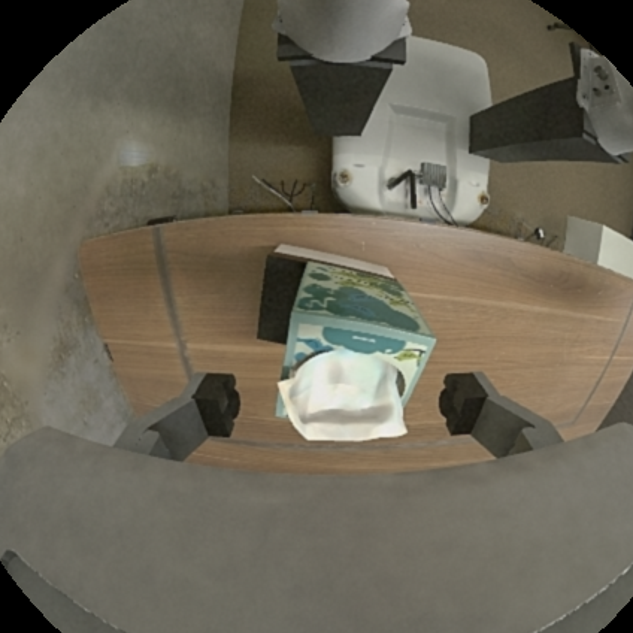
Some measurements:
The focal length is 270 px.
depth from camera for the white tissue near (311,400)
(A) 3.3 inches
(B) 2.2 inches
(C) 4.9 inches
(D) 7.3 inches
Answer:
D
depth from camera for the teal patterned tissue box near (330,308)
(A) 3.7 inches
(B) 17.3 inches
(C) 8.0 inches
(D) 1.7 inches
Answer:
C
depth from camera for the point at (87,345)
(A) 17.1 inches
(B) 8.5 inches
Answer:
A
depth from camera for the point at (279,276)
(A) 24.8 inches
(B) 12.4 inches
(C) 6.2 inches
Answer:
B
